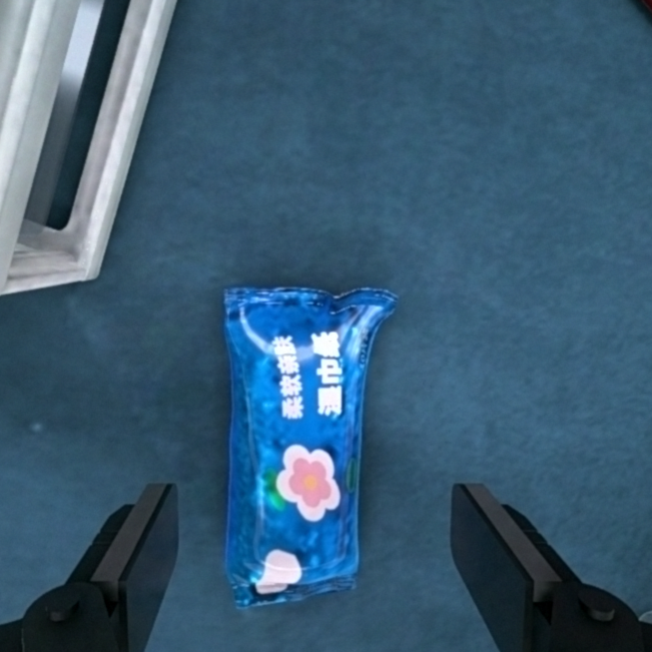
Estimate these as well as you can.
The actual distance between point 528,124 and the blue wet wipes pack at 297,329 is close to 12.4 centimeters.
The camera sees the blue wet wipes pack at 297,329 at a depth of 16.4 centimeters.
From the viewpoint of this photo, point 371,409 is 20.1 centimeters away.
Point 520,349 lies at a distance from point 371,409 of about 6.7 centimeters.
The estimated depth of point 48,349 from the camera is 18.4 centimeters.
